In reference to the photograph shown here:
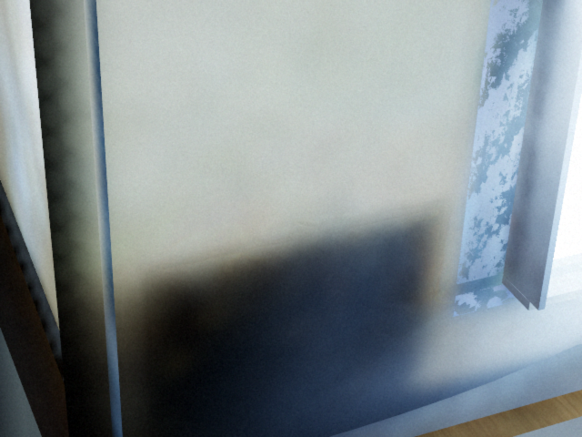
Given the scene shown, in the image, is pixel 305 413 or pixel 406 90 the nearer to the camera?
pixel 406 90

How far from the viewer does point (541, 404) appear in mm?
3584

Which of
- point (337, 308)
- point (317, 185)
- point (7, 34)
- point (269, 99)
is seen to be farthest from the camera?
point (7, 34)

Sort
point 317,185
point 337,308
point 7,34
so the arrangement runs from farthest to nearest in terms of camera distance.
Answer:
point 7,34 → point 337,308 → point 317,185

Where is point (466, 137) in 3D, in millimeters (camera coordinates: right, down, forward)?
(417, -192, 2974)

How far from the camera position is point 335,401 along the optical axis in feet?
10.69

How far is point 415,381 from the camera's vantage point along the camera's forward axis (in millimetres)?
3342

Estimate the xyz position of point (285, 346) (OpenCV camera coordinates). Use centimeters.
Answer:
(-1.2, 31.6, 308.8)

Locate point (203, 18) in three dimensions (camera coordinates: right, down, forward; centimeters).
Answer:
(-17.8, -40.5, 253.0)

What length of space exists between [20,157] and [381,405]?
127.3 centimetres

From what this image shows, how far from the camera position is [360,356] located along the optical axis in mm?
3211

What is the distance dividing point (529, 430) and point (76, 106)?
1.68 m

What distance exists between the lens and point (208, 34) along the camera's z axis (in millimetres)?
2553

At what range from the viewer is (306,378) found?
10.410 feet

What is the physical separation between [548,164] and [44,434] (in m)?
1.55

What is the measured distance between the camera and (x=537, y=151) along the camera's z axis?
299.5cm

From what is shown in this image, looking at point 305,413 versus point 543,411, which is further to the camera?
point 543,411

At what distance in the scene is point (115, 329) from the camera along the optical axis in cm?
271.3

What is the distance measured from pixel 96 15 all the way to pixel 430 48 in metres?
0.83

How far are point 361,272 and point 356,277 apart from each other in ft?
0.06

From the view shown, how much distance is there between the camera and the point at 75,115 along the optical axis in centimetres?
252.7

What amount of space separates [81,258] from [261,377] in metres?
0.63
